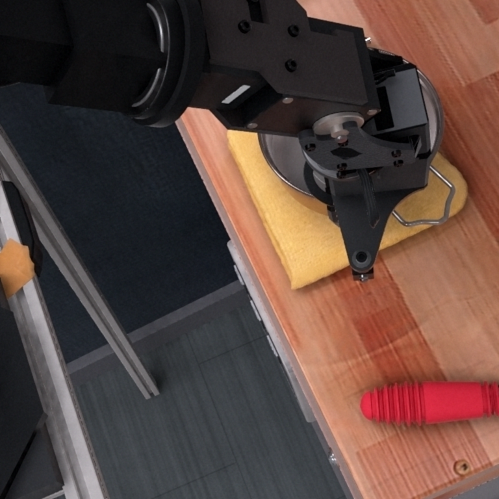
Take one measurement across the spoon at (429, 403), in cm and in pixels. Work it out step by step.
Physical size ~ 2.3 cm
Edges: (428, 381), (431, 423)
Size in pixels = sqrt((431 - 428)**2 + (423 - 381)**2) = 42 px
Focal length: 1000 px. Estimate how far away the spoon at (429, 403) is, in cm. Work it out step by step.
Distance from the camera = focal length * physical size / size in pixels = 1000 * 2.3 / 42 = 54.8 cm
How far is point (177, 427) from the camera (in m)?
1.339
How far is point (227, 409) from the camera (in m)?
1.339
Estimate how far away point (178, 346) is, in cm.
138.0
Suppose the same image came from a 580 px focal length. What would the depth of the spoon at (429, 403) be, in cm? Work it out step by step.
Distance from the camera = focal length * physical size / size in pixels = 580 * 2.3 / 42 = 31.8 cm
